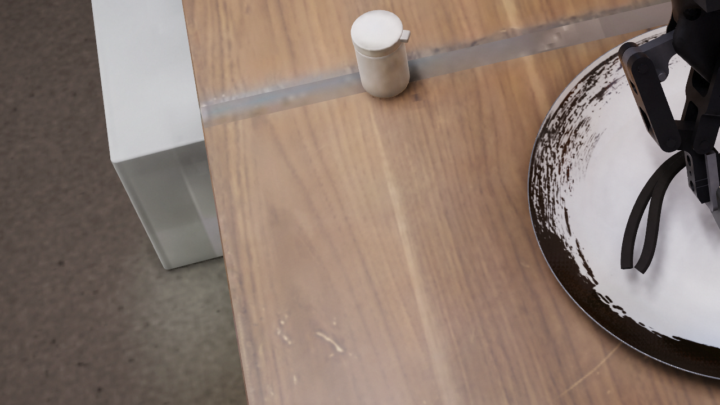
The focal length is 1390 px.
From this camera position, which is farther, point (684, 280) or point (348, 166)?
point (348, 166)

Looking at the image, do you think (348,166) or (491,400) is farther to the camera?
(348,166)

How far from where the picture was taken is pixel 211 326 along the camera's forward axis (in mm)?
1846

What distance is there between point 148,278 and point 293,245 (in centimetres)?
106.6

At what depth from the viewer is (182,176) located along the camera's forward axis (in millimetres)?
1733

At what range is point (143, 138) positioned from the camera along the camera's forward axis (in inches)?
66.66

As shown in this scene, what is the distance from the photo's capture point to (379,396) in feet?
2.631

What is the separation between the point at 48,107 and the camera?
82.21 inches

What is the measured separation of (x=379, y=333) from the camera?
824 mm

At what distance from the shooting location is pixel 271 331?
2.738 ft

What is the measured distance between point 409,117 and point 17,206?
120.8 cm

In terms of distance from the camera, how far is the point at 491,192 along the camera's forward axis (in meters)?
0.868

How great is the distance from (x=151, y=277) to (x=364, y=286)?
1.097 meters

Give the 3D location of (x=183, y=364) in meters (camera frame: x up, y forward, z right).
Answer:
(-0.212, 1.820, -0.231)

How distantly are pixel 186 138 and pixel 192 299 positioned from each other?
0.922ft

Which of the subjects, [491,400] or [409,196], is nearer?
[491,400]

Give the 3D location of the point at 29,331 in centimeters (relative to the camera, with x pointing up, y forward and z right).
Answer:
(-17.4, 187.8, -44.6)
